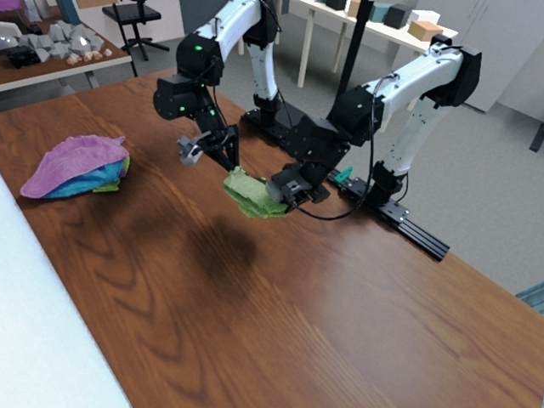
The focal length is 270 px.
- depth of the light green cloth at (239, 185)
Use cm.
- ~60.4 centimetres.
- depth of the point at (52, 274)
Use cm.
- ~62.1 centimetres.
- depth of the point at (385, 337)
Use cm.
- ~59.6 centimetres.
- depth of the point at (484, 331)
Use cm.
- ~61.8 centimetres.
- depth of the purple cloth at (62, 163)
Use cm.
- ~75.6 centimetres.
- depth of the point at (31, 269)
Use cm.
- ~51.9 centimetres.
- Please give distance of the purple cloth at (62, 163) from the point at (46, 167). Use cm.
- ~5.5 centimetres.
